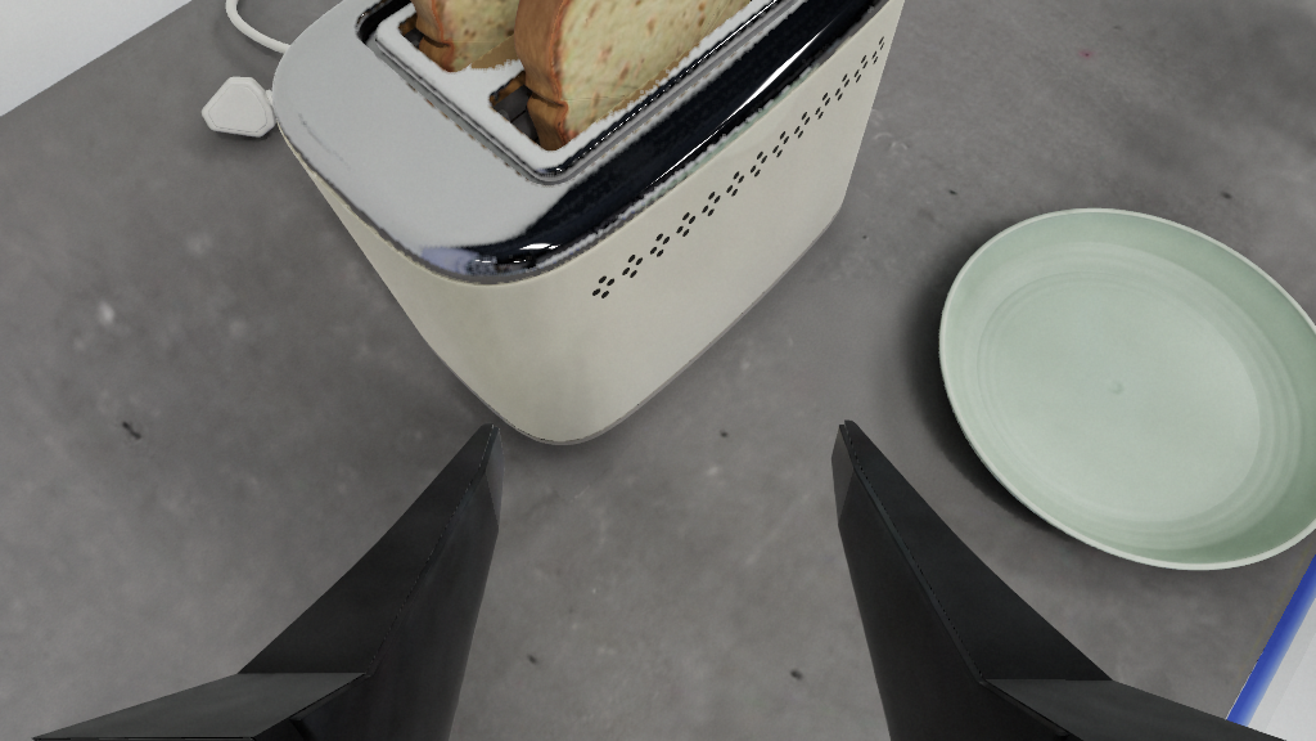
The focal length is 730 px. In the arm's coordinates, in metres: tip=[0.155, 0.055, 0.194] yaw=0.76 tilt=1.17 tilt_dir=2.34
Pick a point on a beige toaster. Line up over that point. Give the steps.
Beige toaster: at (744, 167)
Where the gripper would land: (676, 604)
Offset right in the image: about 0.028 m
Offset up in the image: about 0.137 m
Image right, in the arm's axes = (cos(yaw), sin(yaw)) = (cos(0.76), sin(0.76)) = (0.725, 0.689)
Image up, in the arm's axes = (-sin(yaw), cos(yaw)) = (-0.689, 0.725)
Move = offset right * image right + offset up * image up = 0.028 * (0.725, 0.689) + 0.137 * (-0.689, 0.725) = (-0.074, 0.119) m
New position = tip + move = (0.155, 0.055) + (-0.074, 0.119) = (0.081, 0.174) m
Length of the move = sqrt((-0.074)^2 + 0.119^2) = 0.140 m
Lined up to begin with (within 0.02 m)? 0.140 >= 0.02, so no
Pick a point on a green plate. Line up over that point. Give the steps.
Green plate: at (1117, 363)
Where the gripper would land: (676, 604)
Offset right in the image: about 0.238 m
Offset up in the image: about 0.123 m
Image right, in the arm's axes = (cos(yaw), sin(yaw)) = (cos(0.76), sin(0.76)) = (0.725, 0.689)
Image up, in the arm's axes = (-sin(yaw), cos(yaw)) = (-0.689, 0.725)
Move = offset right * image right + offset up * image up = 0.238 * (0.725, 0.689) + 0.123 * (-0.689, 0.725) = (0.088, 0.253) m
New position = tip + move = (0.155, 0.055) + (0.088, 0.253) = (0.243, 0.308) m
Length of the move = sqrt(0.088^2 + 0.253^2) = 0.268 m
Lined up to begin with (within 0.02 m)? 0.268 >= 0.02, so no
